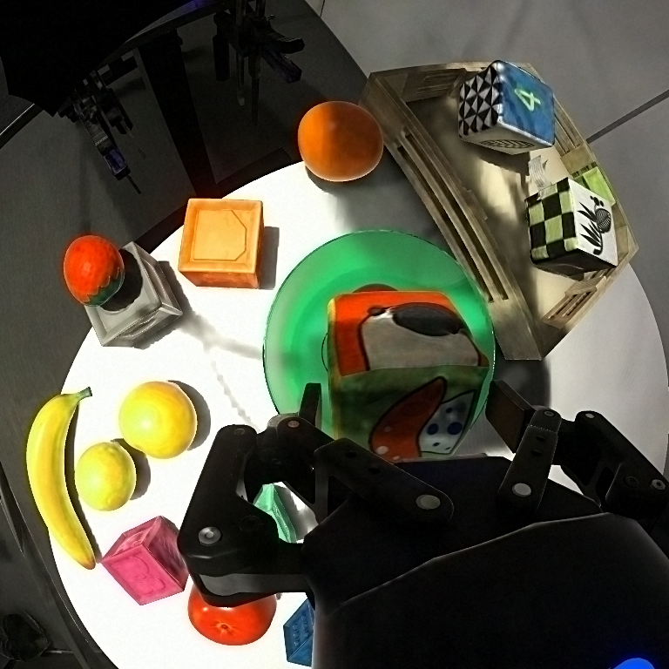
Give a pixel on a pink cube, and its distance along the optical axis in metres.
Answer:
(156, 569), 0.184 metres

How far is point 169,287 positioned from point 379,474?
233 mm

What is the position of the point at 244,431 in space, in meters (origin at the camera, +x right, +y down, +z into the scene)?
(-0.031, 0.033, 0.105)

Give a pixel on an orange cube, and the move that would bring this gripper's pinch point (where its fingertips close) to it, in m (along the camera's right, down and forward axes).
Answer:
(226,259), offset (-0.109, -0.079, 0.038)

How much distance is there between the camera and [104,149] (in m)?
0.227

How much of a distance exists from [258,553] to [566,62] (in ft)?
2.964

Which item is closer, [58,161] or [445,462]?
[445,462]

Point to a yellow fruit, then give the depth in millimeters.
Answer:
[162,422], 194 millimeters

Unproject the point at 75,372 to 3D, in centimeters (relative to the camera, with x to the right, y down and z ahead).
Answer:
(-22.9, 3.3, 22.6)

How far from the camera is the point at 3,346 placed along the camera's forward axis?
78.1cm

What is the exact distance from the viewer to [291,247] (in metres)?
0.269

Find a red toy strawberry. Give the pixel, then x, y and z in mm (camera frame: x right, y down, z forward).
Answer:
(85, 270), at (-144, -37, 150)

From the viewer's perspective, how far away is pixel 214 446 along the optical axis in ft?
0.313

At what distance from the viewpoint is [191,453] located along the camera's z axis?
244mm

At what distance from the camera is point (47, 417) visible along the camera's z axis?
0.637ft

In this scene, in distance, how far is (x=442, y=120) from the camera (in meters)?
0.302

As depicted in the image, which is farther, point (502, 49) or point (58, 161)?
point (58, 161)

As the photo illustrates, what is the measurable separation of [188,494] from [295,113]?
1243mm

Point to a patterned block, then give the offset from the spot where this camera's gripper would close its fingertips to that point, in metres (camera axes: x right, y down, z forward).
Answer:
(511,125), offset (0.129, -0.224, 0.064)

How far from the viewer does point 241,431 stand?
10.5 cm

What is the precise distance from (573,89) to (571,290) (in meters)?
0.567

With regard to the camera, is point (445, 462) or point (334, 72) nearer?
point (445, 462)

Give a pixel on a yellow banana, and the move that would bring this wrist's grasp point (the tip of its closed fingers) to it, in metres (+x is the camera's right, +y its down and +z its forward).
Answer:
(50, 422), offset (-0.273, 0.045, 0.026)
